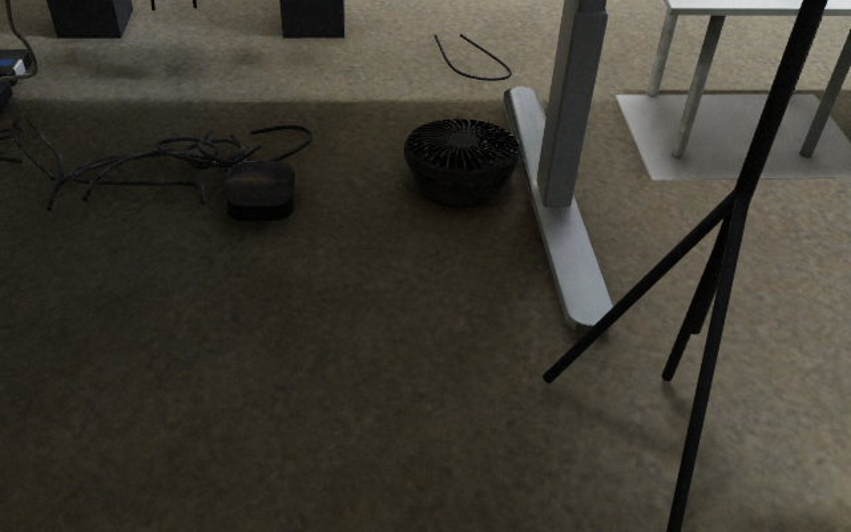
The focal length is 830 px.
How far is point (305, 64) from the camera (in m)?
1.821
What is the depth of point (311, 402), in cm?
115.6
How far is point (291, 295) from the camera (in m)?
1.305
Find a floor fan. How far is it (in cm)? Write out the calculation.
Pixel: (460, 162)
Opposite edges: (404, 158), (515, 168)
Span in the image = sqrt((515 - 404)^2 + (168 - 158)^2) = 111 px
Real span ≈ 19.5 cm
Distance = focal length * real span / span in the image = 830 * 19.5 / 111 = 145.8 cm
